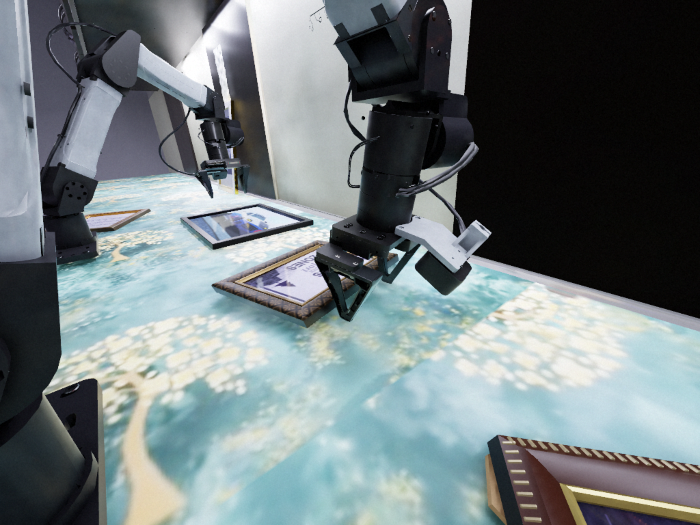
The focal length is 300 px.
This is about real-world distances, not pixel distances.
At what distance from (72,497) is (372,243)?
243mm

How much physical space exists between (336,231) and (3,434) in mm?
236

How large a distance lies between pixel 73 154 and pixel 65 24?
0.905ft

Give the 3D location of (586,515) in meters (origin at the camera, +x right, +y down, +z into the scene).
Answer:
(0.111, 0.118, 0.138)

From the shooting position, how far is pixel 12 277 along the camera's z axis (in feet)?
0.349

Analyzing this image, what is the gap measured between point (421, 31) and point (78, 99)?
2.317ft

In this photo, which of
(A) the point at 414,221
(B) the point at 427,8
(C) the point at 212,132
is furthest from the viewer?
(C) the point at 212,132

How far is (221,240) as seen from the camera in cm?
58.2

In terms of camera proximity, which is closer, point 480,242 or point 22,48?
point 22,48

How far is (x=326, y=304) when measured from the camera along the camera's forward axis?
31.9 cm

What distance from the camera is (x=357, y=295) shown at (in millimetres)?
291

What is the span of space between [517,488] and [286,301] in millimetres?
248

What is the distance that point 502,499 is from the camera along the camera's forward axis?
15.1 centimetres

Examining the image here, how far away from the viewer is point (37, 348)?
0.116m

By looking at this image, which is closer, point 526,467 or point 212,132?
point 526,467

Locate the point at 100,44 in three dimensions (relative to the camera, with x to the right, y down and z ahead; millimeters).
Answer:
(-525, -457, 621)

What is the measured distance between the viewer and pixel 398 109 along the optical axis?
0.827ft

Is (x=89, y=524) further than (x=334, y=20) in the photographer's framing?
No

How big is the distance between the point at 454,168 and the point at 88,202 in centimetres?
69.4

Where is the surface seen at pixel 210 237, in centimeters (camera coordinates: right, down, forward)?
(-28.8, -5.1, 60.9)

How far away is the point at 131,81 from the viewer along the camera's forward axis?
622mm

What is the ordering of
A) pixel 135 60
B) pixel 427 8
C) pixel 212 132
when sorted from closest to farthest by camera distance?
pixel 427 8 → pixel 135 60 → pixel 212 132

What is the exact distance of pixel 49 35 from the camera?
573 millimetres
